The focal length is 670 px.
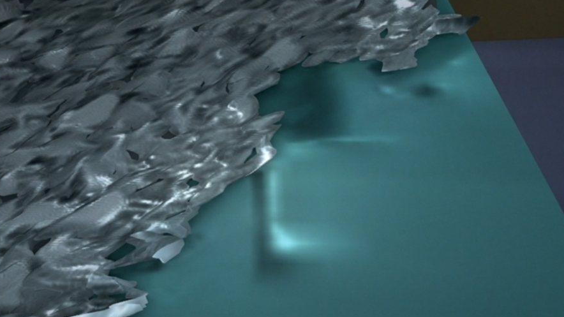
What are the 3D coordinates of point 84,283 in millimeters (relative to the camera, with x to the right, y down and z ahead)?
(-113, 71, 379)

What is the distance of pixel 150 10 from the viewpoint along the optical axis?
0.576 m

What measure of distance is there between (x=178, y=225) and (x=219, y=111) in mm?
116

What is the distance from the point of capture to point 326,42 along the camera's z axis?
0.579 meters

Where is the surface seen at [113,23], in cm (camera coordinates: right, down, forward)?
(-14.2, -11.3, 55.8)

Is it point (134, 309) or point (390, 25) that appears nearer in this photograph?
point (134, 309)

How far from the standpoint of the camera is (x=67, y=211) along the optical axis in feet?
1.353

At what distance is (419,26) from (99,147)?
314 millimetres

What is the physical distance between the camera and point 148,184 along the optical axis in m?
0.437

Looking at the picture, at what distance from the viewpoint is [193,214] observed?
1.394 feet

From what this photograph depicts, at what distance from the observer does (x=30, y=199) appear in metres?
0.414

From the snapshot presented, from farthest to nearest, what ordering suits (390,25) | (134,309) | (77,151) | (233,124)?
(390,25) → (233,124) → (77,151) → (134,309)

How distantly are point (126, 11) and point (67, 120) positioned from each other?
14.9cm

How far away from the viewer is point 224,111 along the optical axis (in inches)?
19.51

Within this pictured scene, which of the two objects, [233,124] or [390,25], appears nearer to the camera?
[233,124]

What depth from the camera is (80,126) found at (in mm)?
464

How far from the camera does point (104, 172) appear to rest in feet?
1.434

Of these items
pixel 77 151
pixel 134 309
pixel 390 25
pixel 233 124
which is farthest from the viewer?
pixel 390 25

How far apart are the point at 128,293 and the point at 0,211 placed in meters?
0.098

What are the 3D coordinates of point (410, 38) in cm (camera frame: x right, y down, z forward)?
(11.3, -10.6, 60.1)

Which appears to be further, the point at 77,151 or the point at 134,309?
the point at 77,151

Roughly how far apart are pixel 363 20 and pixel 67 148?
29.6cm

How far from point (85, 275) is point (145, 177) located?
8.3 centimetres
